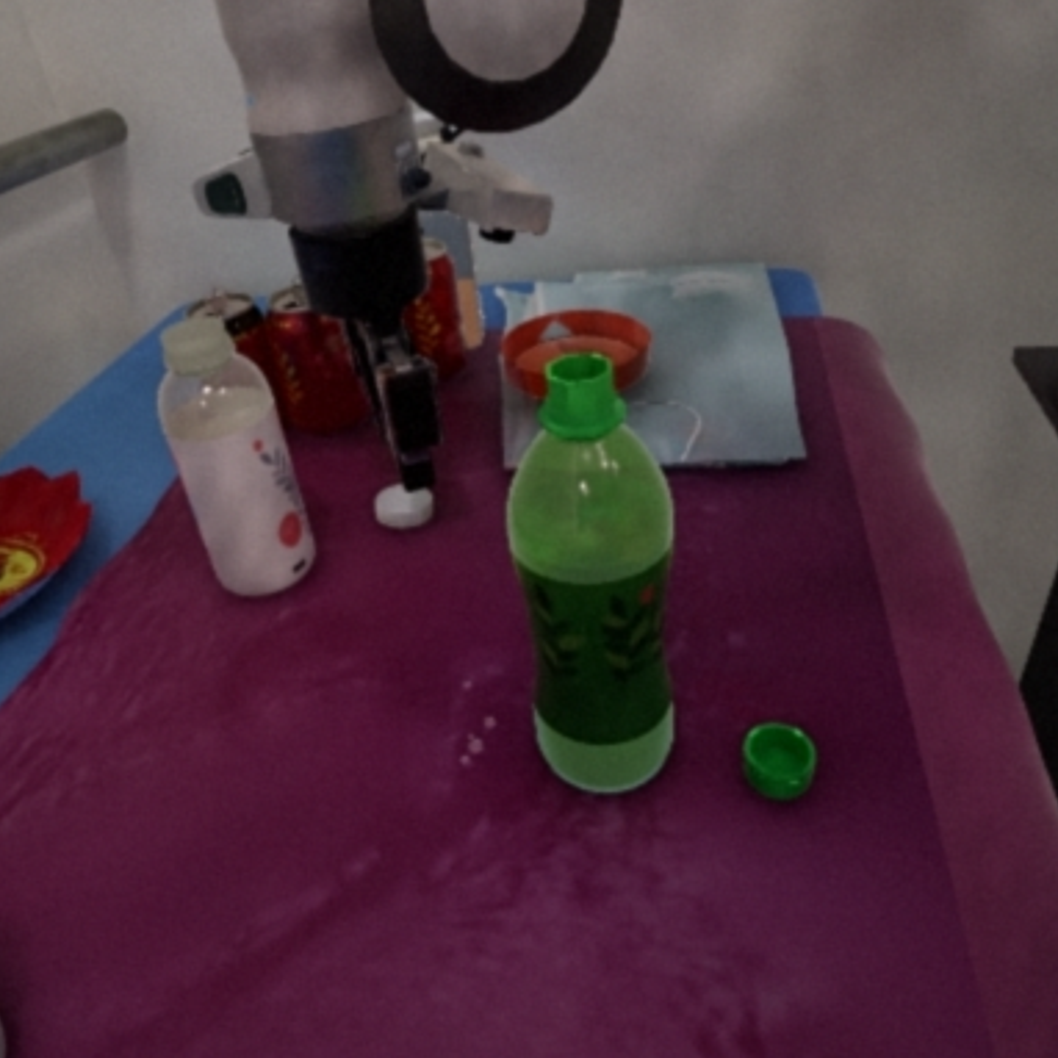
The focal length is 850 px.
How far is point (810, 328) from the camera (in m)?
0.753
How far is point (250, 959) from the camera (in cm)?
34.9
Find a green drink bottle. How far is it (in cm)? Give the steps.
Location: (610, 655)
Edge pixels: (515, 571), (670, 571)
Apparent size = 670 - 515 = 155 px
Actual size: about 6.0 cm
Depth = focal length * actual size / apparent size = 850 * 6.0 / 155 = 32.9 cm
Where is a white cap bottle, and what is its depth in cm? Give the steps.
Location: (203, 411)
Edge pixels: (186, 318), (276, 590)
Apparent size = sqrt((276 - 186)^2 + (590 - 318)^2) = 287 px
Actual size: about 17.3 cm
Depth = focal length * actual size / apparent size = 850 * 17.3 / 287 = 51.2 cm
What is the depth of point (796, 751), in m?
0.391
